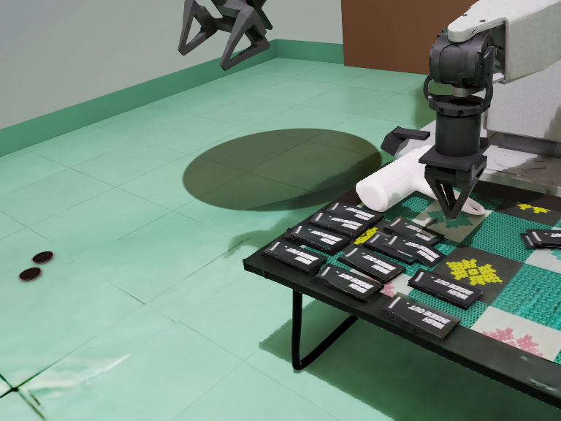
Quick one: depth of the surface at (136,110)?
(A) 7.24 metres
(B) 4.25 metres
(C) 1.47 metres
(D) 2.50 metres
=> D
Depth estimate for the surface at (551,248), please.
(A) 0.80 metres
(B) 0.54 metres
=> A
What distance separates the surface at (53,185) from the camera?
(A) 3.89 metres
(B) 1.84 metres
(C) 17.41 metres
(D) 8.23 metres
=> B
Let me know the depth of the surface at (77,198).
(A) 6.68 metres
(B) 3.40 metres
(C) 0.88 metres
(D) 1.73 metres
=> D
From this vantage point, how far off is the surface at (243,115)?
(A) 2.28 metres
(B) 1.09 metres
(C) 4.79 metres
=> A
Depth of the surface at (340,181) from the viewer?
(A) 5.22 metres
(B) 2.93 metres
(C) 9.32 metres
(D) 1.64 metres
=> D
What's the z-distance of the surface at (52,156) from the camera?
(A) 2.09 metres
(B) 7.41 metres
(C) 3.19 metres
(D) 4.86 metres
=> A
